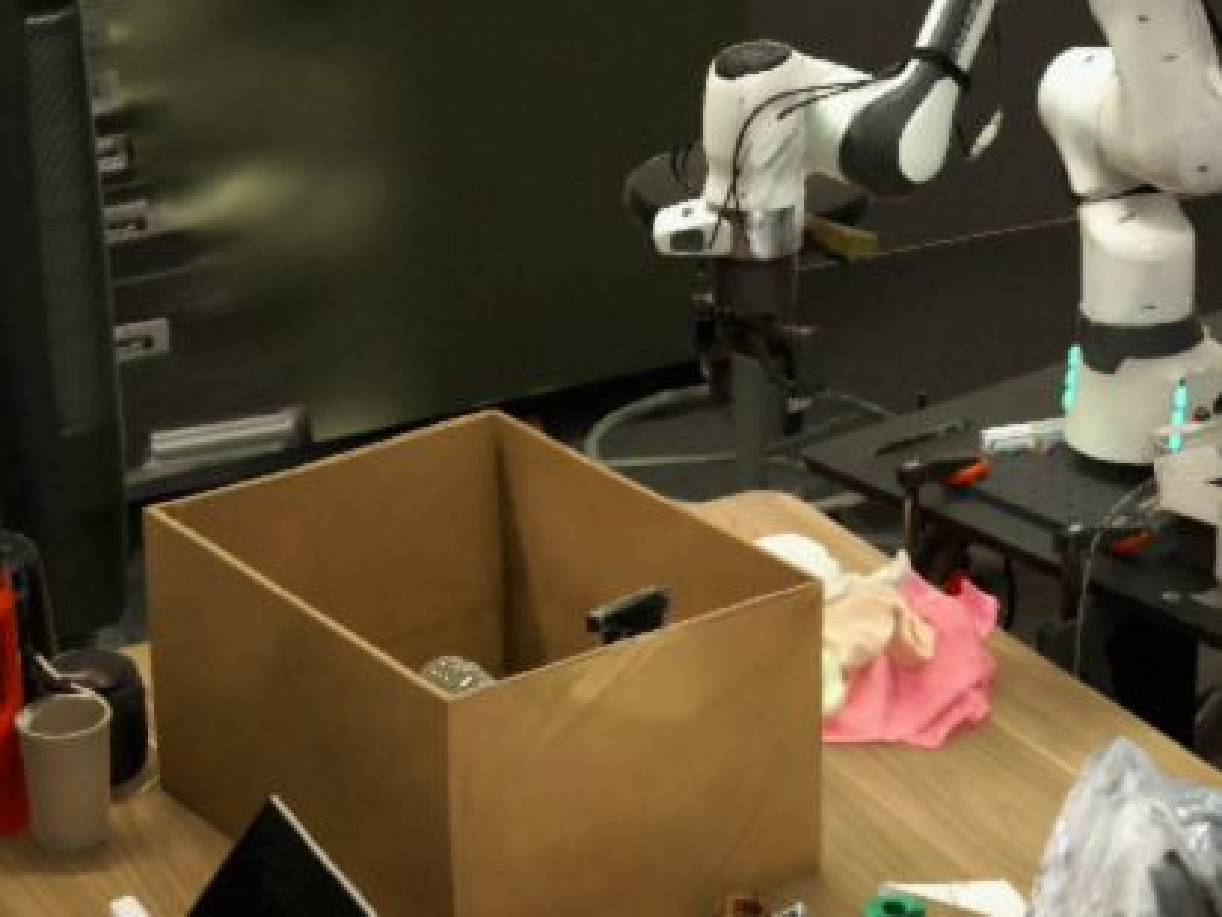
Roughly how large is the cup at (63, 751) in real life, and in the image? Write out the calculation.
Actual size ≈ 12.7 cm
Endpoints: (63, 695), (63, 848)
Size in pixels = 848 - 695 = 153 px
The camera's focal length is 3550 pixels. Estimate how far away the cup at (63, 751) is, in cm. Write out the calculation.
Distance = focal length * actual size / size in pixels = 3550 * 12.7 / 153 = 294.7 cm
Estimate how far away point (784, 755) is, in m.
2.864
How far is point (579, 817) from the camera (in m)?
2.737
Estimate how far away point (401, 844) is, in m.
2.737
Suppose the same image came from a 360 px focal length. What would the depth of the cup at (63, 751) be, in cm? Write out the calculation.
Distance = focal length * actual size / size in pixels = 360 * 12.7 / 153 = 29.9 cm
